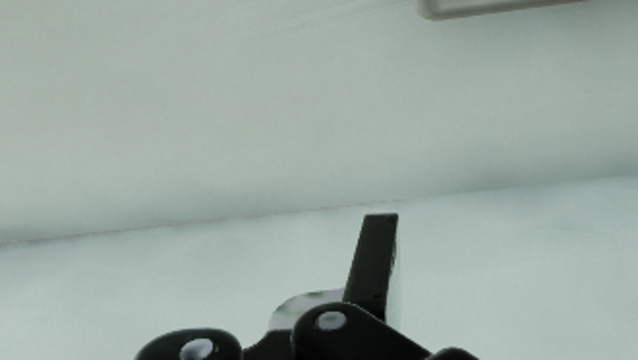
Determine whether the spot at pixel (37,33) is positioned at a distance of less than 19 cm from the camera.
nope
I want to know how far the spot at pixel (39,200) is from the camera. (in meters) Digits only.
0.408
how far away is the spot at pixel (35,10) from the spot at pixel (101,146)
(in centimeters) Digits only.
8.5
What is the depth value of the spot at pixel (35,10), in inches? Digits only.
11.4
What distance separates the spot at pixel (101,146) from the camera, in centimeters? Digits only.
36.2
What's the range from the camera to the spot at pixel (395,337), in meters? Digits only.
0.106
